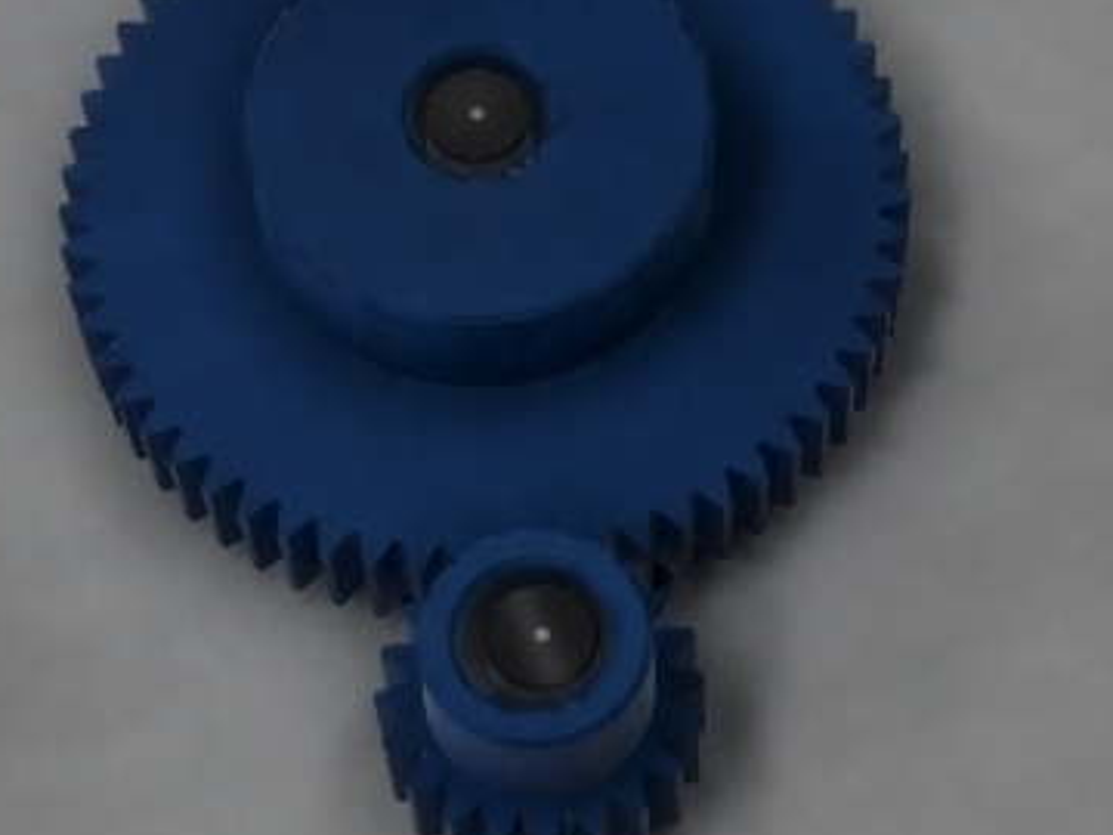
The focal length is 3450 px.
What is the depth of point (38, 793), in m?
0.244
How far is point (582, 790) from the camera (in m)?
0.233
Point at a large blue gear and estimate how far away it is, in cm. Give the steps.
Location: (375, 286)
Opposite edges: (61, 259), (905, 180)
Size in the image = sqrt((905 - 61)**2 + (259 - 180)**2) = 848 px
True size ~ 6.2 cm
Distance = focal length * true size / size in the image = 3450 * 6.2 / 848 = 25.2 cm
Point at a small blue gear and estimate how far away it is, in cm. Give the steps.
Location: (570, 765)
Opposite edges: (377, 711), (704, 711)
Size in the image = 704 - 377 = 327 px
True size ~ 2.3 cm
Distance = focal length * true size / size in the image = 3450 * 2.3 / 327 = 24.3 cm
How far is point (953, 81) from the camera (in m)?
0.271
